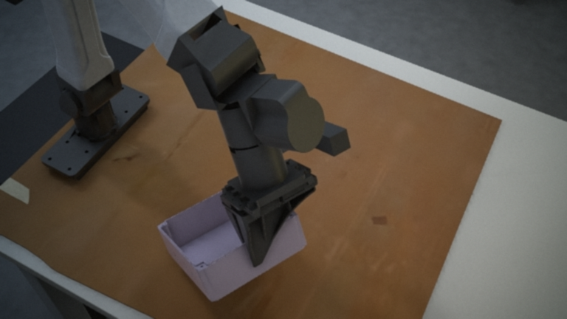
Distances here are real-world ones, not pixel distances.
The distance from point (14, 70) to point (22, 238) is 1.457 m.
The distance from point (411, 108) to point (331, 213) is 0.274 m.
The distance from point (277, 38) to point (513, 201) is 0.535 m.
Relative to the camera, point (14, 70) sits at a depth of 2.094 m.
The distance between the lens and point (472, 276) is 0.832 m.
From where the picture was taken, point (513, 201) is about 0.915 m away.
